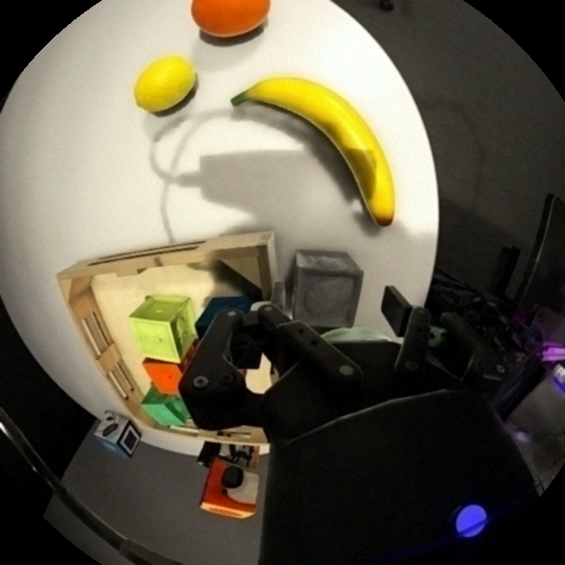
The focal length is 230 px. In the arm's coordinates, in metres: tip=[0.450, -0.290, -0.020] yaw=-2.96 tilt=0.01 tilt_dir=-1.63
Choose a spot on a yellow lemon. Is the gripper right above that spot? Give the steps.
Yellow lemon: at (177, 72)
Spot straight below the gripper: (332, 284)
Gap right in the image ≈ -0.132 m
Gap up in the image ≈ 0.184 m
Image right, in the arm's axes = (cos(yaw), sin(yaw)) = (cos(-2.96), sin(-2.96)) = (-0.984, -0.181)
Image up, in the arm's axes = (-sin(yaw), cos(yaw)) = (0.181, -0.984)
Move = gap right · image right + gap up · image up = -0.132 · (-0.984, -0.181) + 0.184 · (0.181, -0.984) = (0.163, -0.157) m
New position = tip + move = (0.450, -0.290) + (0.163, -0.157) = (0.613, -0.447) m
Length of the move = √(0.163² + (-0.157)²) = 0.226 m
Lined up (within 0.02 m)? 0.226 ≥ 0.02, so no
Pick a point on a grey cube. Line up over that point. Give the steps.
Grey cube: at (340, 289)
Spot straight below the gripper: (332, 284)
Gap right in the image ≈ 0.008 m
Gap up in the image ≈ -0.003 m
Image right, in the arm's axes = (cos(yaw), sin(yaw)) = (cos(-2.96), sin(-2.96)) = (-0.984, -0.181)
Image up, in the arm's axes = (-sin(yaw), cos(yaw)) = (0.181, -0.984)
Move = gap right · image right + gap up · image up = 0.008 · (-0.984, -0.181) + (-0.003) · (0.181, -0.984) = (-0.008, 0.002) m
New position = tip + move = (0.450, -0.290) + (-0.008, 0.002) = (0.442, -0.288) m
Length of the move = √((-0.008)² + 0.002²) = 0.008 m
Lined up already (within 0.02 m)? 0.008 < 0.02, so yes
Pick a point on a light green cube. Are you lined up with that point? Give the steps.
Light green cube: at (167, 319)
Spot straight below the gripper: (332, 284)
Gap right in the image ≈ -0.155 m
Gap up in the image ≈ -0.047 m
Image right, in the arm's axes = (cos(yaw), sin(yaw)) = (cos(-2.96), sin(-2.96)) = (-0.984, -0.181)
Image up, in the arm's axes = (-sin(yaw), cos(yaw)) = (0.181, -0.984)
Move = gap right · image right + gap up · image up = -0.155 · (-0.984, -0.181) + (-0.047) · (0.181, -0.984) = (0.144, 0.074) m
New position = tip + move = (0.450, -0.290) + (0.144, 0.074) = (0.594, -0.216) m
Length of the move = √(0.144² + 0.074²) = 0.162 m
Lined up (within 0.02 m)? 0.162 ≥ 0.02, so no
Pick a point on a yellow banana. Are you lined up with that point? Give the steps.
Yellow banana: at (364, 147)
Spot straight below the gripper: (332, 284)
Gap right in the image ≈ 0.022 m
Gap up in the image ≈ 0.111 m
Image right, in the arm's axes = (cos(yaw), sin(yaw)) = (cos(-2.96), sin(-2.96)) = (-0.984, -0.181)
Image up, in the arm's axes = (-sin(yaw), cos(yaw)) = (0.181, -0.984)
Move = gap right · image right + gap up · image up = 0.022 · (-0.984, -0.181) + 0.111 · (0.181, -0.984) = (-0.002, -0.113) m
New position = tip + move = (0.450, -0.290) + (-0.002, -0.113) = (0.448, -0.403) m
Length of the move = √((-0.002)² + (-0.113)²) = 0.113 m
Lined up (within 0.02 m)? 0.113 ≥ 0.02, so no
